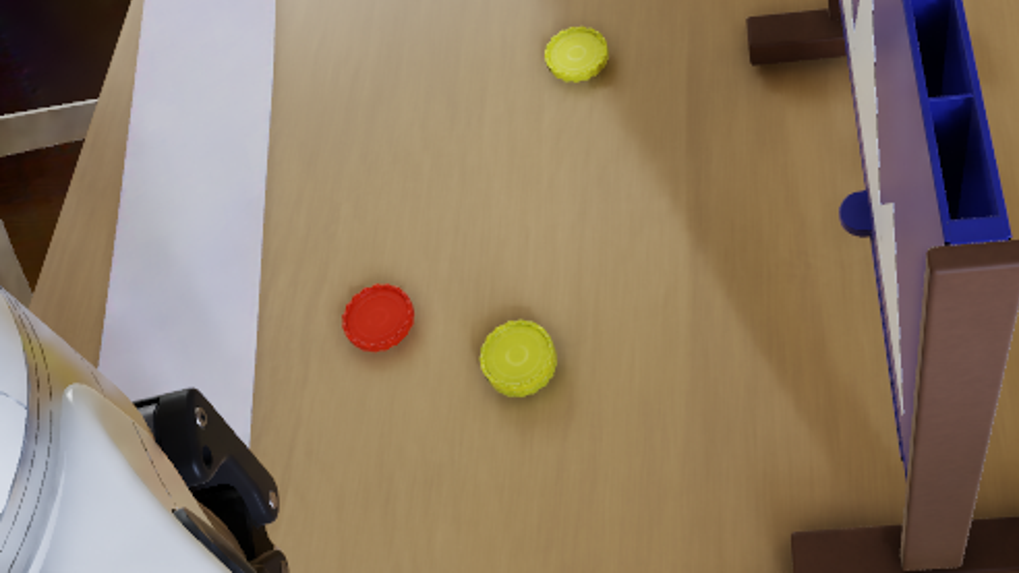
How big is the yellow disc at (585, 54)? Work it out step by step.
True span ≈ 3.3 cm
Endpoints: (545, 54), (608, 54)
Apparent span = 608 − 545 = 63 px
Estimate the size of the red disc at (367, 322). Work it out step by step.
True span ≈ 3.1 cm
Endpoints: (345, 334), (409, 302)
Apparent span = √((409 − 345)² + (334 − 302)²) = 72 px
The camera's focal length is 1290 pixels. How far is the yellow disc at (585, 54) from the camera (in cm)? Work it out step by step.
Distance from the camera = focal length × true span ÷ apparent span = 1290 × 3.3 ÷ 63 = 67.6 cm
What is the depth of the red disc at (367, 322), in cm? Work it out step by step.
Distance from the camera = focal length × true span ÷ apparent span = 1290 × 3.1 ÷ 72 = 55.5 cm
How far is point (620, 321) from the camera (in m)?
0.569
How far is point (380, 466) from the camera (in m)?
0.545
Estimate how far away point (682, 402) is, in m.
0.544
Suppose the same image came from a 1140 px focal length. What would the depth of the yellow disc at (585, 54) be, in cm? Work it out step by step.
Distance from the camera = focal length × true span ÷ apparent span = 1140 × 3.3 ÷ 63 = 59.7 cm
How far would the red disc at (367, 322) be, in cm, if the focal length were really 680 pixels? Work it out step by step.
Distance from the camera = focal length × true span ÷ apparent span = 680 × 3.1 ÷ 72 = 29.3 cm
